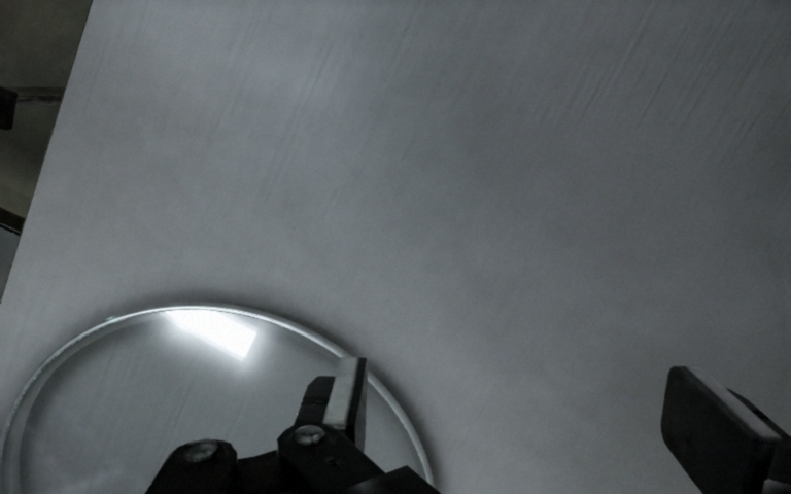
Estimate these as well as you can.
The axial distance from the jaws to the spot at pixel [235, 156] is 14.8 cm.
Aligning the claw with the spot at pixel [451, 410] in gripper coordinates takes 0.3 cm to the left and 8.9 cm down.
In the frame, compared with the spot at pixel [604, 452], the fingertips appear higher.
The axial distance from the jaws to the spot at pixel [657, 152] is 14.0 cm.
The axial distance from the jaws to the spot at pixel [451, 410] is 14.4 cm.
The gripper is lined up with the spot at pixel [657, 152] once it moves 9.1 cm to the right and 4.9 cm up.
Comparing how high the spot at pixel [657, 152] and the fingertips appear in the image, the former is higher.
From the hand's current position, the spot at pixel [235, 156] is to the left.
